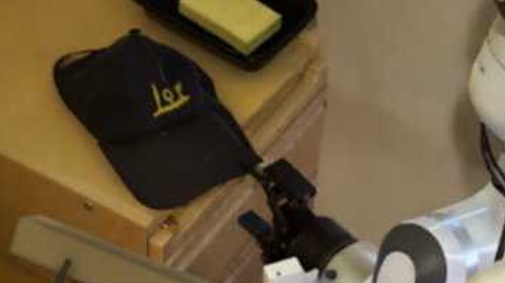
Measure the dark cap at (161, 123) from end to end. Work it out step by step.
Physical span ≈ 21.3 cm
Opposite edges: (105, 48), (210, 188)
Span in the image = √((210 − 105)² + (188 − 48)²) = 175 px
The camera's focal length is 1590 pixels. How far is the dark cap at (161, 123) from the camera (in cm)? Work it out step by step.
Distance from the camera = focal length × physical span / span in the image = 1590 × 21.3 / 175 = 193.5 cm
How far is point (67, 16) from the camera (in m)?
2.006
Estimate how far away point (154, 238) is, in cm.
180.9
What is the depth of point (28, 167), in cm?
183.4
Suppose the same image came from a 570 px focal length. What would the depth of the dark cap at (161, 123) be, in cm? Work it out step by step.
Distance from the camera = focal length × physical span / span in the image = 570 × 21.3 / 175 = 69.4 cm
